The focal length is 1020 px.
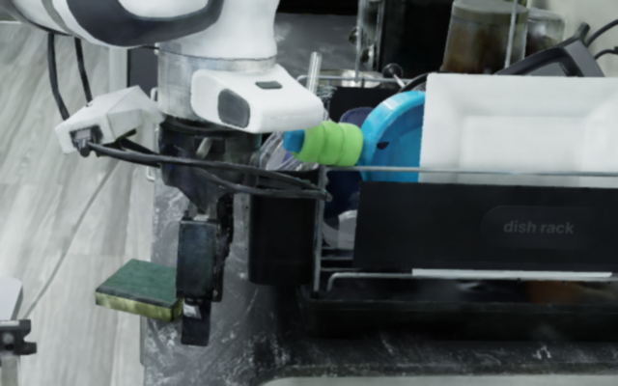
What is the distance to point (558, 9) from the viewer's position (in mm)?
1589

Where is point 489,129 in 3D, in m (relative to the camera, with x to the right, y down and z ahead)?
(0.155, -0.054, 0.882)

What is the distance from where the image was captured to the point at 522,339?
94.2 cm

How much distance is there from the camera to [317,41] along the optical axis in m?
1.999

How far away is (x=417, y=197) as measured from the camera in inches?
34.43

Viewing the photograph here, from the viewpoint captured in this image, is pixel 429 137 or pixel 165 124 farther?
pixel 429 137

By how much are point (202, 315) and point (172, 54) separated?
0.193m

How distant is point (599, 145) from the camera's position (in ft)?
2.929

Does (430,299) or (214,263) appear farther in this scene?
(430,299)

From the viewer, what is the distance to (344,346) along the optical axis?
915mm

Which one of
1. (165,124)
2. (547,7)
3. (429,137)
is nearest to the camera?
(165,124)

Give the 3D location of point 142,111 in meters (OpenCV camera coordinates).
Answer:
(-0.122, -0.060, 0.753)

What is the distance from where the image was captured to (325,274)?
1017 mm

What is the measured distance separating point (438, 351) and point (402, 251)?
10.1cm

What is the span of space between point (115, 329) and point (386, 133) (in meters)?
1.864

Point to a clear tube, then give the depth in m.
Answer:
(310, 85), 0.961 m

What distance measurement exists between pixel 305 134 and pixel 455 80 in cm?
13.8

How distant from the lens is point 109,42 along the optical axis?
67.2 cm

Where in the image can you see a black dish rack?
(585, 221)
